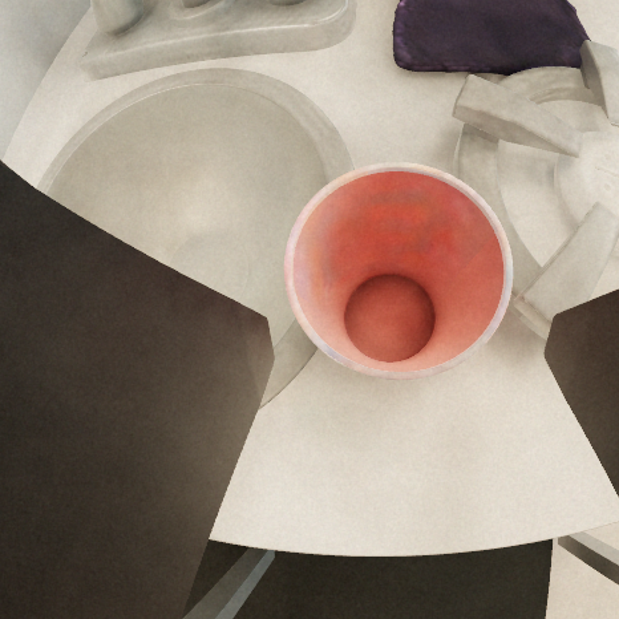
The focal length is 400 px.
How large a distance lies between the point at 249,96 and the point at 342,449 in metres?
0.145

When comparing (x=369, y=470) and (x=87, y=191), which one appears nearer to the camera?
(x=369, y=470)

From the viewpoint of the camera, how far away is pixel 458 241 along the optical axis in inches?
3.34

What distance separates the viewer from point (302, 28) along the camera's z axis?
14.4 cm

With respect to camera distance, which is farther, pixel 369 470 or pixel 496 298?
pixel 369 470

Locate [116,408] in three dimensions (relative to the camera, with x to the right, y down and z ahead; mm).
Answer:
(-19, 10, 36)

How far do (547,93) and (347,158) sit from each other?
0.091 meters

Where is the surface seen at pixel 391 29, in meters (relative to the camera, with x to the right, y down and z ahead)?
(0.035, -0.132, 0.151)

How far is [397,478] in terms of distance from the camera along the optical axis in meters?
0.111

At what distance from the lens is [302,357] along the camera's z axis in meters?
0.123

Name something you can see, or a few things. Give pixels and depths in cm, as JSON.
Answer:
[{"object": "red cup", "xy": [413, 247], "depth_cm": 10.3}, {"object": "purple cloth", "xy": [461, 27], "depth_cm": 13.7}]

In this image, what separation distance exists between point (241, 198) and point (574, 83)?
0.560ft

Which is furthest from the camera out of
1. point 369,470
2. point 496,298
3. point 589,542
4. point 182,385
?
point 589,542

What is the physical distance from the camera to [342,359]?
68mm

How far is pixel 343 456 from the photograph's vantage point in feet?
0.379

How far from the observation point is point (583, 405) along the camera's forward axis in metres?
0.059

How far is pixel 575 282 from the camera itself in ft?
0.299

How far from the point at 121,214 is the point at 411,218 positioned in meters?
0.166
